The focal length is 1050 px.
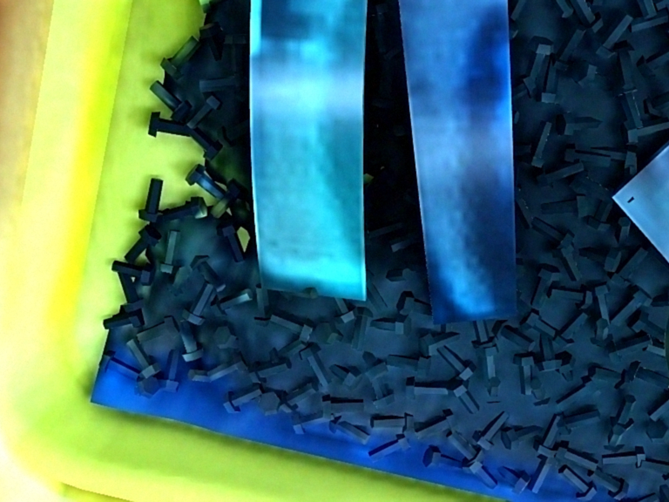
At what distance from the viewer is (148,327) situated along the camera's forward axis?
0.581 feet

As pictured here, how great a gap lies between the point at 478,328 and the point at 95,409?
0.066 metres

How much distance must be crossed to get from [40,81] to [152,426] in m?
0.064

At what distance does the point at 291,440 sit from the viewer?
0.582 feet

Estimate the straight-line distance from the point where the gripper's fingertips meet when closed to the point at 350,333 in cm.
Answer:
8.3

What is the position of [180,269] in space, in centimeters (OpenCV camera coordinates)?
(-2.5, 0.3, 16.9)

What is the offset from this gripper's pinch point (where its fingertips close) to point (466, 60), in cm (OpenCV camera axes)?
(2.4, -3.2, 6.3)

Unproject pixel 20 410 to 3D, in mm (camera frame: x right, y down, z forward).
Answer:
(-50, 25, 166)

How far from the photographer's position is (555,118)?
0.525 feet

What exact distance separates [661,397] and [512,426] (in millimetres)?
25

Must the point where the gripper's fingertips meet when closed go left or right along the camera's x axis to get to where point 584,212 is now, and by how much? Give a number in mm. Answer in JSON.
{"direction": "right", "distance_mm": 43}

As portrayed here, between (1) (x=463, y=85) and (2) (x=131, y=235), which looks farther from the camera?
(2) (x=131, y=235)

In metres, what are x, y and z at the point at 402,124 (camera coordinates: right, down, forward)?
(0.010, -0.019, 0.161)

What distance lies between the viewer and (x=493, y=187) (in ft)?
0.517

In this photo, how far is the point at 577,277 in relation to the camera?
0.167 m

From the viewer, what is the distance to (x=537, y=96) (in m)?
0.158

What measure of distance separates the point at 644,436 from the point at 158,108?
0.316 feet

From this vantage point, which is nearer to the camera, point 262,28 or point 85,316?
point 262,28

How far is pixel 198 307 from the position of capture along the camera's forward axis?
0.566 ft

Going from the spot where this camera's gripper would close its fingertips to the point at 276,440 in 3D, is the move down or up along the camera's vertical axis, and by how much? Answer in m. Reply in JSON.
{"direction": "down", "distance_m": 0.028}

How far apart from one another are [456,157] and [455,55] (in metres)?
0.015

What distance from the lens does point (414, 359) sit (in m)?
0.171

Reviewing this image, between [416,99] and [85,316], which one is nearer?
[416,99]

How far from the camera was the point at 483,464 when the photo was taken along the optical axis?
0.583 feet
